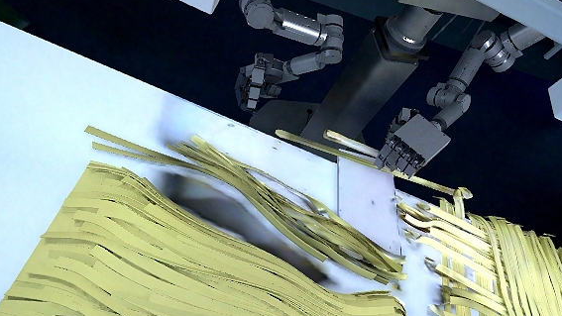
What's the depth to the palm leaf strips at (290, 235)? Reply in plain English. Estimated at 1.12 m.
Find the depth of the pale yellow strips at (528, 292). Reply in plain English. Approximately 1.30 m.
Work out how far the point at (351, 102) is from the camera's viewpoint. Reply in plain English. Around 1.41 m.
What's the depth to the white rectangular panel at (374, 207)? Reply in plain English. Looks like 1.27 m.
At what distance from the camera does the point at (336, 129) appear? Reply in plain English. About 1.54 m.
